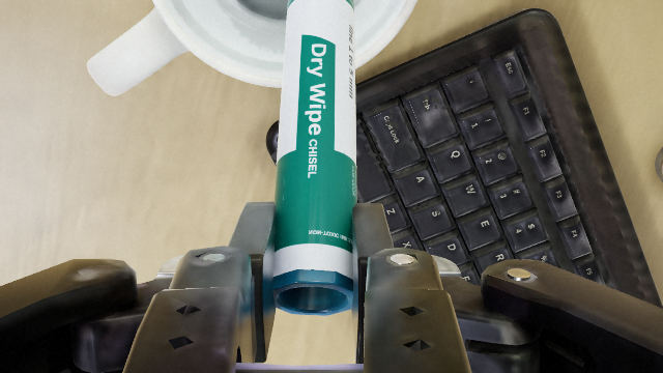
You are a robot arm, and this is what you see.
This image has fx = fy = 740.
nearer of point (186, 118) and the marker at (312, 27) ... The marker at (312, 27).
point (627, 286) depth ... 36.3 centimetres.
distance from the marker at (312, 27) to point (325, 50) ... 0.8 centimetres.
